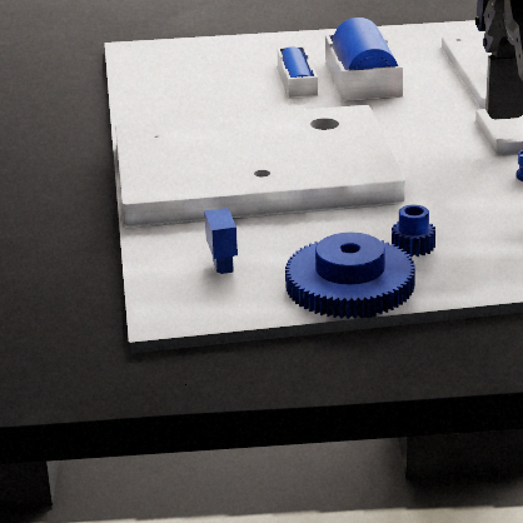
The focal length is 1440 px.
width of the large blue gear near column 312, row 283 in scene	6cm.
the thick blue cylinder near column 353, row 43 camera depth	91cm.
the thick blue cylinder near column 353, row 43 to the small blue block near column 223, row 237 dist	25cm.
